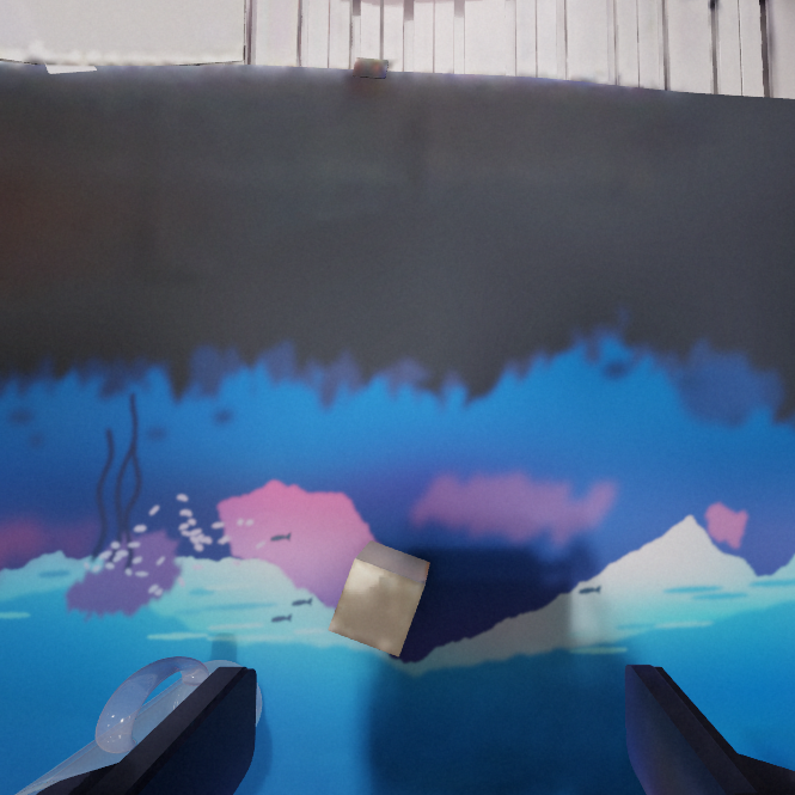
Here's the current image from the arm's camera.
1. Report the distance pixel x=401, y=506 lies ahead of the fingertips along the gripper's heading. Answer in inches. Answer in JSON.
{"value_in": 8.7}
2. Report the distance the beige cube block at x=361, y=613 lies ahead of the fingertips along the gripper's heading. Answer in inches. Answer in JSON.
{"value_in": 6.7}
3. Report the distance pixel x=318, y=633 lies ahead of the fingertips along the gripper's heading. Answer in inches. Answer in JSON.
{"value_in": 8.7}
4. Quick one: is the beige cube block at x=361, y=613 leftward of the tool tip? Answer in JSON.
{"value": true}
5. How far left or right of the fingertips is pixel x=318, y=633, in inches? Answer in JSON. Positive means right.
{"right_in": -4.2}
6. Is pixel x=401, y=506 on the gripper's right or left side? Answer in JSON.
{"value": "left"}
